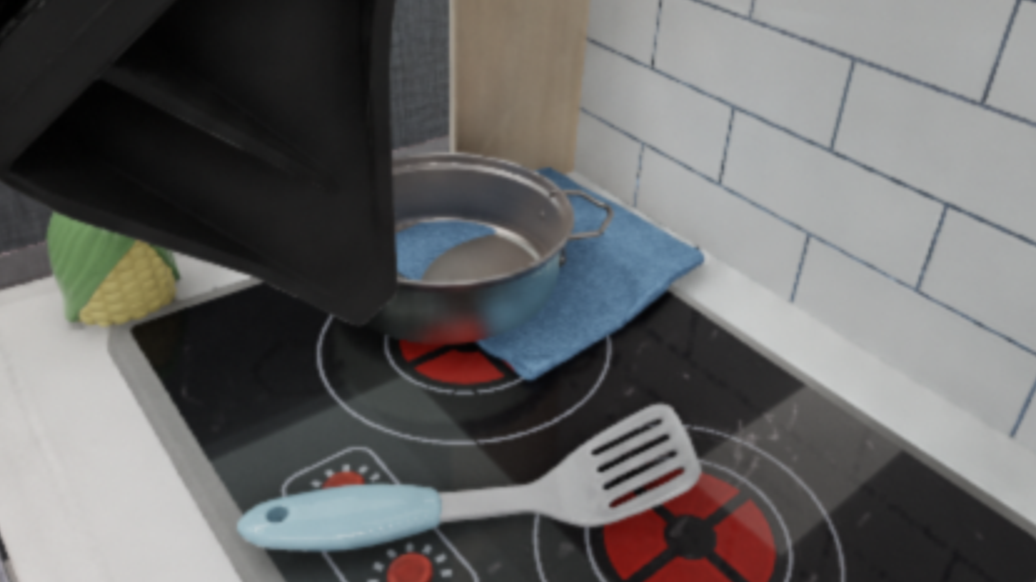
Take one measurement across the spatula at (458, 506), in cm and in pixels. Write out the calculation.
Physical size: about 11.6 cm
Edge pixels: (289, 549), (693, 449)
Size in pixels = sqrt((693 - 289)^2 + (549 - 449)^2) = 416 px
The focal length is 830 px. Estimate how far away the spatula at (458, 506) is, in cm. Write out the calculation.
Depth = focal length * physical size / size in pixels = 830 * 11.6 / 416 = 23.1 cm
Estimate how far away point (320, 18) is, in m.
0.14
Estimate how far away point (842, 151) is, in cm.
32.0
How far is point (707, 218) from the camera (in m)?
0.38
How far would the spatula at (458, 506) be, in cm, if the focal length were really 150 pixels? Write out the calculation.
Depth = focal length * physical size / size in pixels = 150 * 11.6 / 416 = 4.2 cm
